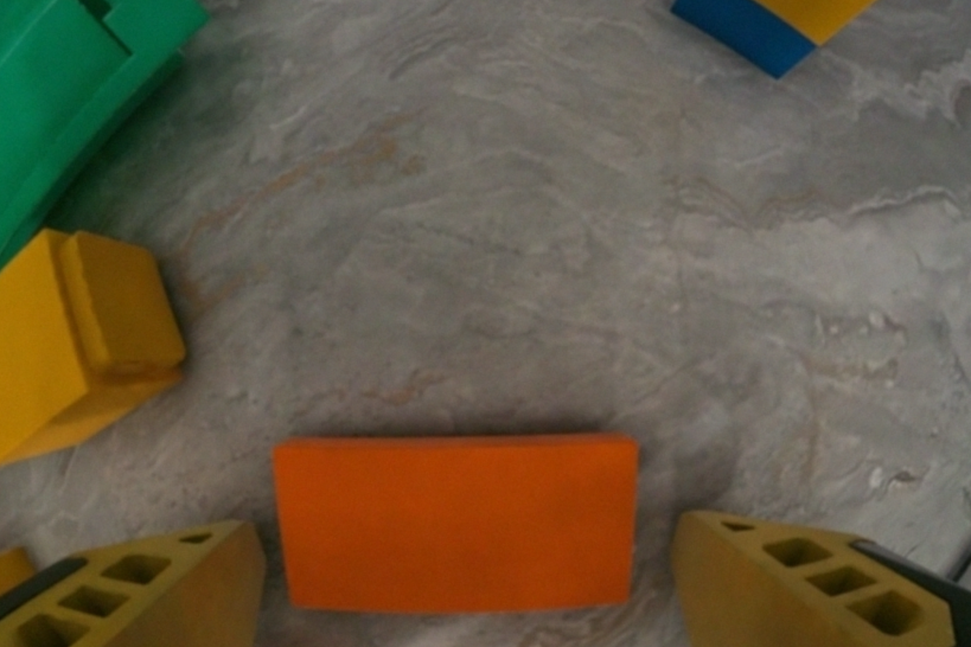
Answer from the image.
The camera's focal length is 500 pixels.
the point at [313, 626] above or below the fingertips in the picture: Below.
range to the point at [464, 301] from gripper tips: 48 millimeters.
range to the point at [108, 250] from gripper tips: 91 millimeters.
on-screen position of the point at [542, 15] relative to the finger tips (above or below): Above.
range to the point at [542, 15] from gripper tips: 116 millimeters.
